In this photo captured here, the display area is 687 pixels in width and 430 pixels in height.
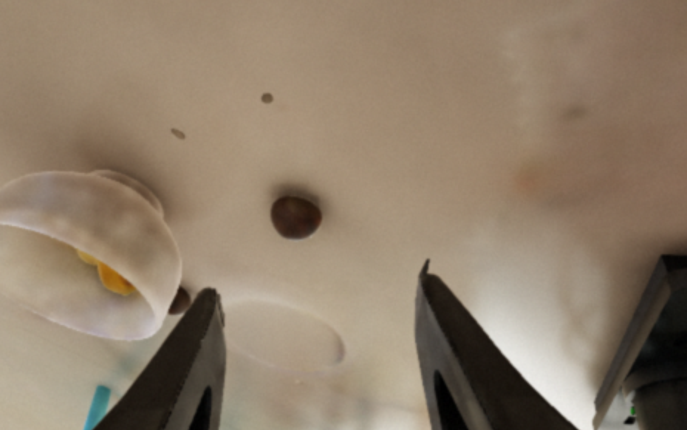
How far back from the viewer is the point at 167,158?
0.248m

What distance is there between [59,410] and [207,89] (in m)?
0.830

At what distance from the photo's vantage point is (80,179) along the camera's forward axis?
0.224 metres

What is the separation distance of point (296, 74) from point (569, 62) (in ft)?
0.346

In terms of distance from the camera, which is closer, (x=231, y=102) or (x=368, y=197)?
(x=231, y=102)

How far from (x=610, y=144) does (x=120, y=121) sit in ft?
0.761

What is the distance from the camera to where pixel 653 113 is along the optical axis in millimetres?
177

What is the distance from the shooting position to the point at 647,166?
0.196 meters

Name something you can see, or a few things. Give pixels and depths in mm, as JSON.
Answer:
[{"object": "white bowl", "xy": [27, 215], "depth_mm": 202}, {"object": "brown chestnut", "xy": [296, 210], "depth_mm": 239}]

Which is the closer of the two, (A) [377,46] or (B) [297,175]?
(A) [377,46]

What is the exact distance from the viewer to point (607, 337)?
29.5 centimetres

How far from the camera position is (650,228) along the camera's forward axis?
0.221 meters

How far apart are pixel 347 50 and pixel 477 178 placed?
8.6 cm

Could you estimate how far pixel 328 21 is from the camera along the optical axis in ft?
0.564

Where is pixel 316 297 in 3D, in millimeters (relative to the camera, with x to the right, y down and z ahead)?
(-20, 59, 328)

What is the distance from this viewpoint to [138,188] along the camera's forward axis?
0.265m

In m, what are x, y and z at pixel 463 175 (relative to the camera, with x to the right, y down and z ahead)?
(0.056, -0.019, 0.218)

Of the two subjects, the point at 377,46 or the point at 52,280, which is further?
the point at 52,280
